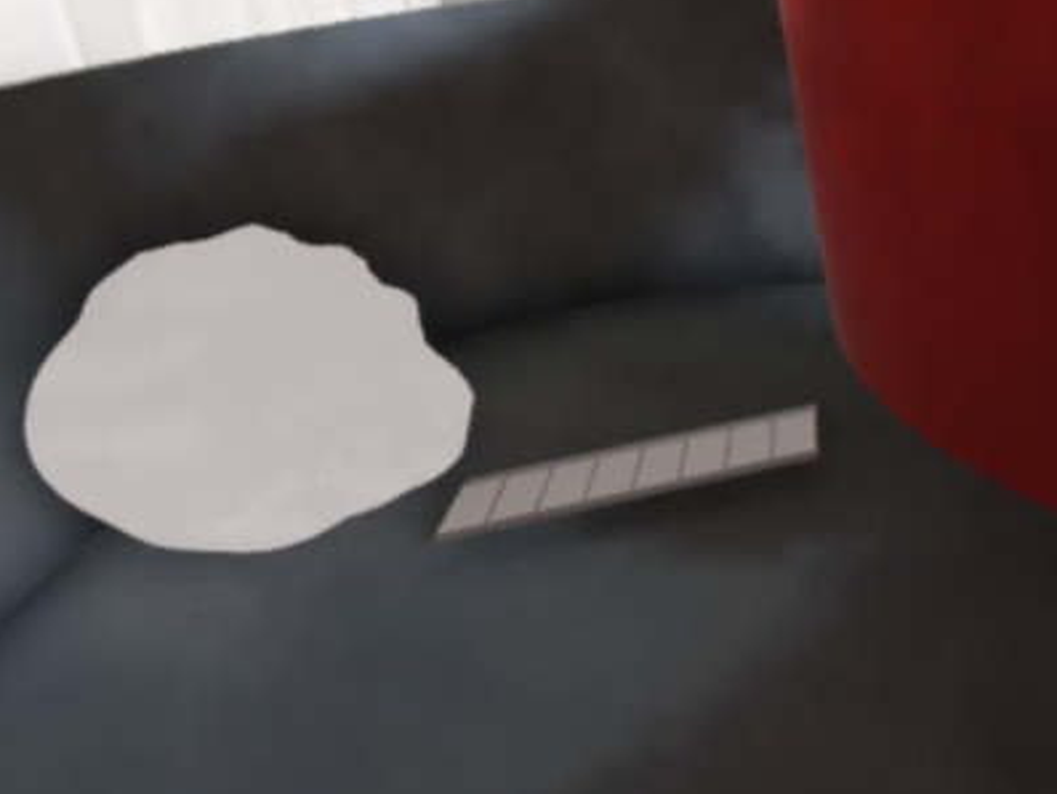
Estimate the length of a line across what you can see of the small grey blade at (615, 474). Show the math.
Real size: about 4.0 cm
Edge pixels: (447, 512), (817, 429)
Size in the image = sqrt((817 - 447)^2 + (512 - 429)^2) = 379 px
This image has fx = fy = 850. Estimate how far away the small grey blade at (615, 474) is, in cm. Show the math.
Distance from the camera = focal length * real size / size in the image = 850 * 4.0 / 379 = 9.0 cm
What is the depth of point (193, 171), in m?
0.10
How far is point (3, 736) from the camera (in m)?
0.07
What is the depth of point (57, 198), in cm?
9.0
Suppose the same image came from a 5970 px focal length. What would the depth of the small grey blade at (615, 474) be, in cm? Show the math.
Distance from the camera = focal length * real size / size in the image = 5970 * 4.0 / 379 = 63.0 cm
